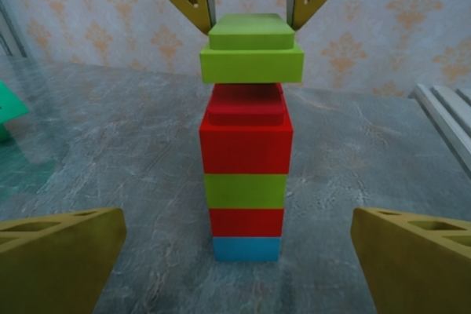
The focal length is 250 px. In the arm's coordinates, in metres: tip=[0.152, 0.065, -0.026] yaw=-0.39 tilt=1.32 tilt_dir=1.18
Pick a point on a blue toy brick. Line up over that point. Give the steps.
Blue toy brick: pixel (257, 245)
Spot straight below the gripper: (240, 266)
Offset right in the image ≈ 0.009 m
Offset up in the image ≈ 0.002 m
Image right, in the arm's axes = (cos(yaw), sin(yaw)) = (cos(-0.39), sin(-0.39)) = (0.925, -0.380)
Image up, in the arm's axes = (-sin(yaw), cos(yaw)) = (0.380, 0.925)
Move = offset right · image right + offset up · image up = 0.009 · (0.925, -0.380) + 0.002 · (0.380, 0.925) = (0.009, -0.002) m
Goal = tip + move = (0.152, 0.065) + (0.009, -0.002) = (0.161, 0.063) m
Distance to move = √(0.009² + (-0.002)²) = 0.009 m
Lined up to begin with (within 0.02 m)? 0.009 < 0.02, so yes
